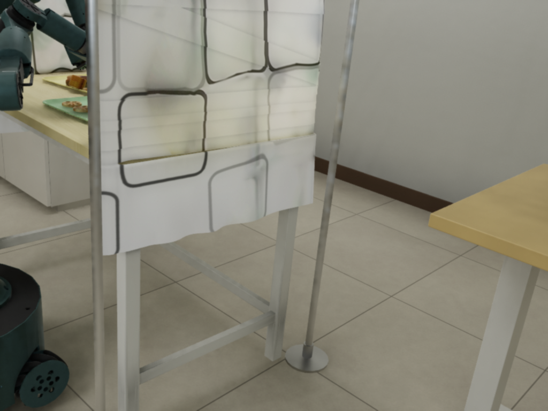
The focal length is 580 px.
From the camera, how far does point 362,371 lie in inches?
71.46

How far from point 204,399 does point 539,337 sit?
125.7cm

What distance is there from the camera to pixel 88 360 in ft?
5.720

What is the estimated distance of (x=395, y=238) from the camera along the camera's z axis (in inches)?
110.89

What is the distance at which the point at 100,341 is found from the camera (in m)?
1.252

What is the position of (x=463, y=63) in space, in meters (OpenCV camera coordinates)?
(0.955, -0.717, 2.907)

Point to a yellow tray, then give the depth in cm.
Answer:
(53, 79), 192.0 cm

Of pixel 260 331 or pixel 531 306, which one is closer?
pixel 260 331

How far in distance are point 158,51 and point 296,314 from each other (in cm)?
120.2

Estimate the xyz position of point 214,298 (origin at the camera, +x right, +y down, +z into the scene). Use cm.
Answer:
(-22.0, 34.5, 214.3)

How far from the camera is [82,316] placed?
1.955m

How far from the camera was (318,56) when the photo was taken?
1.486 m

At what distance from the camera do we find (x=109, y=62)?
1.105m

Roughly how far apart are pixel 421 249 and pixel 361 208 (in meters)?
0.512

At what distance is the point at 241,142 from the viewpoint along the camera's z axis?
139.3 cm

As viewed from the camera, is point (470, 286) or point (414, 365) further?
point (470, 286)

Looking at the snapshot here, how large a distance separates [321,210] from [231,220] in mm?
1674
